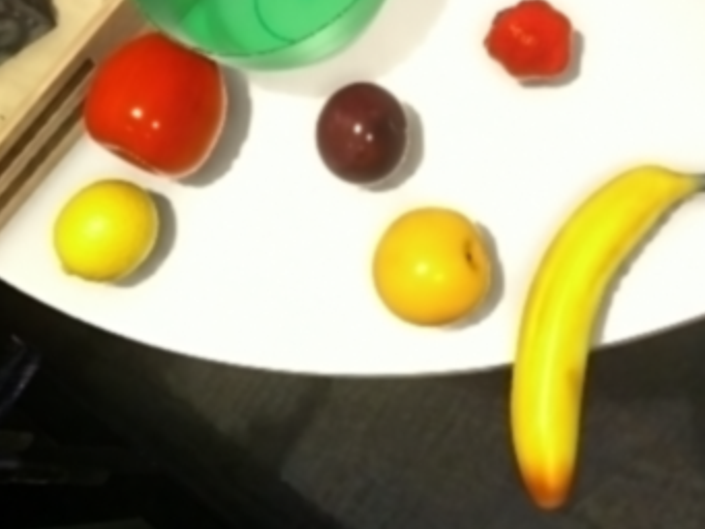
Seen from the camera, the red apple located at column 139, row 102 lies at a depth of 49.1 cm.
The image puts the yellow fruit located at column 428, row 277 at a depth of 44.6 cm.
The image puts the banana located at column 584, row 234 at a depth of 44.8 cm.
